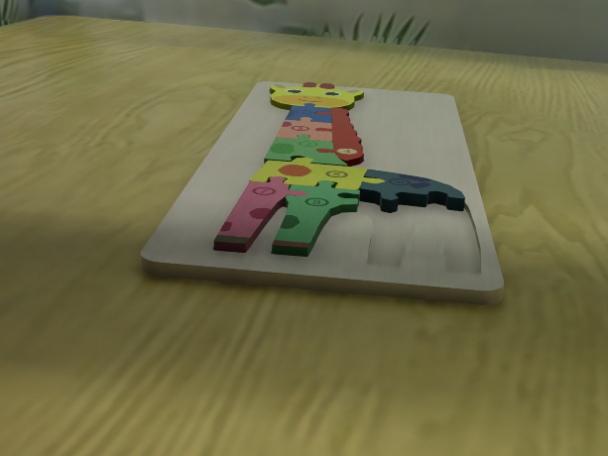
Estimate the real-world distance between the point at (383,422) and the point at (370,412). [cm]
0.6 centimeters
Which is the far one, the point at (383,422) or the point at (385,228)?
The point at (385,228)
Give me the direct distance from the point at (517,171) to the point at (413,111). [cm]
10.9 centimeters
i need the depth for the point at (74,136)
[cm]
47.5 centimeters
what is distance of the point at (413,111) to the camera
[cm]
54.1 centimeters
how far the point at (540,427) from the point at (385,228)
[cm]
14.0 centimeters
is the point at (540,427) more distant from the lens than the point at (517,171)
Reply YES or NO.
NO
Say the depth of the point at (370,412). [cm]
23.5 centimeters
